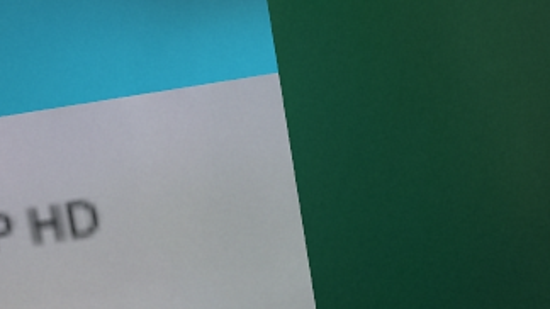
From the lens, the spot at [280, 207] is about 65.9 centimeters away.
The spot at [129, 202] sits 65.7 centimeters from the camera.
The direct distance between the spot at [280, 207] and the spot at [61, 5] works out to 5.7 centimeters.
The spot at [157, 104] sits 64.7 centimeters from the camera.
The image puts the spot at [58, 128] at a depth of 64.8 centimeters.
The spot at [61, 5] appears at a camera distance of 67.8 centimeters.
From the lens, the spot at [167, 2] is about 67.4 centimeters away.
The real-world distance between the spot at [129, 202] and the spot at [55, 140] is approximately 1.8 centimeters.
